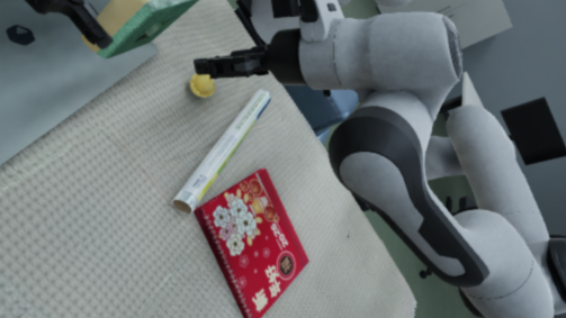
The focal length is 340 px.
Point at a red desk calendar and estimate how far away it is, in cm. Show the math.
Location: (254, 217)
Edges: (229, 188), (279, 296)
Size in pixels = √((279 - 229)² + (296 - 188)²) = 119 px
True size ≈ 20.8 cm
Distance from the camera = focal length × true size / size in pixels = 340 × 20.8 / 119 = 59.4 cm
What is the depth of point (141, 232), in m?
0.46
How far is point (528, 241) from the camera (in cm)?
62.2
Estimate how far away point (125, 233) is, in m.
0.45
